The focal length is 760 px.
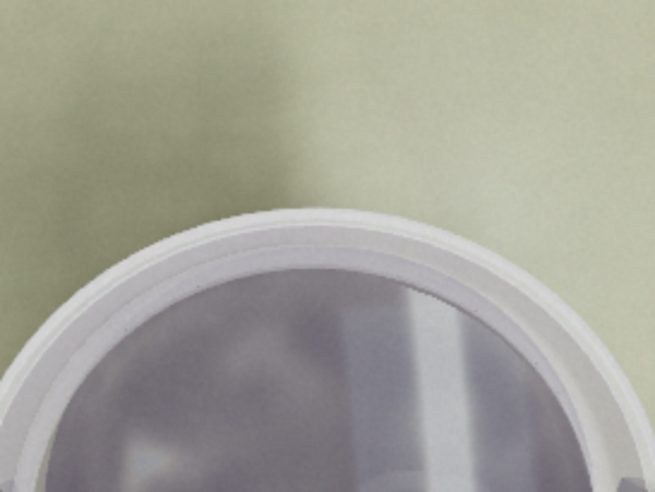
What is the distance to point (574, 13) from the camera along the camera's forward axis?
0.163 m

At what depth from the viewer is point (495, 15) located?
0.162 metres

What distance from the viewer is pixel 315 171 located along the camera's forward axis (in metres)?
0.156

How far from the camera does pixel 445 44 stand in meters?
0.161

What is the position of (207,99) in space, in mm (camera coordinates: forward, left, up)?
(157, 25, 31)

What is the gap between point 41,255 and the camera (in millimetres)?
152

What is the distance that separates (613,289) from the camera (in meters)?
0.155

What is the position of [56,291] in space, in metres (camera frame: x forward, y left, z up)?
(0.151, 0.057, -0.009)

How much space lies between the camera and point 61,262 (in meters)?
0.152

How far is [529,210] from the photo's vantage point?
157 millimetres

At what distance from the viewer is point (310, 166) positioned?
15.6cm
